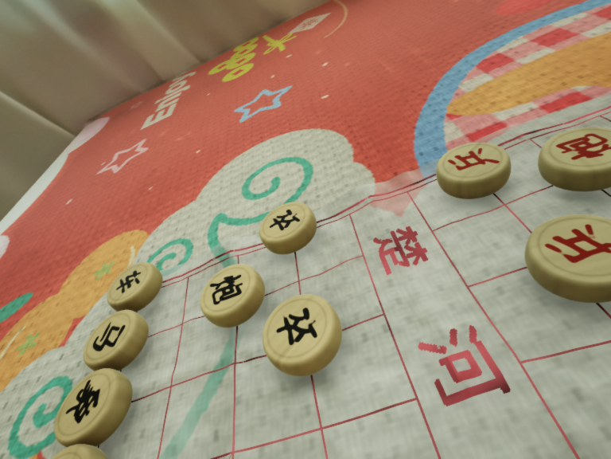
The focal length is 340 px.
Relative to the camera, point <470, 198> sits at a depth of 13.9 cm.
Along the camera's viewing axis, point <282, 366> is 11.0 cm out.
The distance from the camera to point <313, 302> is 12.2 cm.
In camera coordinates, point <597, 288> has a depth of 9.1 cm.
Between point <91, 374> and point <227, 453>, the one more in the foreground is point <227, 453>.
The distance of point <110, 354> from point <470, 198> is about 16.5 cm.
The z-distance from the camera to point <110, 354> is 14.4 cm.
